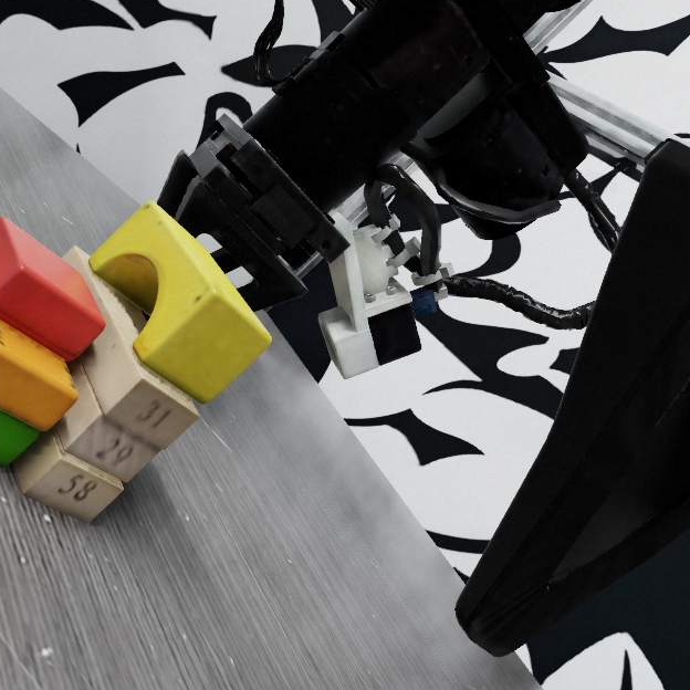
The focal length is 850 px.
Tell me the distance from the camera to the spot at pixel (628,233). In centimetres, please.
12.4 centimeters
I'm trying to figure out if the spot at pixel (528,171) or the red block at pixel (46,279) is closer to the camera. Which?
the red block at pixel (46,279)
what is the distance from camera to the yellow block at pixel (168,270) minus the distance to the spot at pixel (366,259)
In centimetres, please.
-19.0 centimeters
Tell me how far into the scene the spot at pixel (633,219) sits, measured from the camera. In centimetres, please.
12.4 centimeters
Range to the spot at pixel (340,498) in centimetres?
53.5 centimeters
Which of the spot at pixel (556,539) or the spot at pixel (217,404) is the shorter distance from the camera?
the spot at pixel (556,539)
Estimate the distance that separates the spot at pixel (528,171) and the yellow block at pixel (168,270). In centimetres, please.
22.9 centimeters
